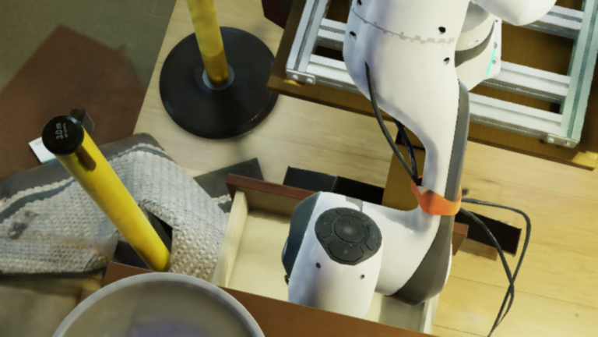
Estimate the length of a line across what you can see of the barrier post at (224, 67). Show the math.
True size: about 34.3 cm
Endpoints: (200, 137), (239, 28)
Size in pixels = sqrt((239 - 200)^2 + (137 - 28)^2) = 116 px
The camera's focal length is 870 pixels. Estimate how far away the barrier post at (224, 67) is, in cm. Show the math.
Depth = focal length * true size / size in pixels = 870 * 34.3 / 116 = 257.2 cm
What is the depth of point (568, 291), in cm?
227.7
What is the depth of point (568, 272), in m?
2.293
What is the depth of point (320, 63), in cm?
153.6
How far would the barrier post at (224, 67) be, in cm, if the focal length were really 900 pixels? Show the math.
Depth = focal length * true size / size in pixels = 900 * 34.3 / 116 = 266.1 cm
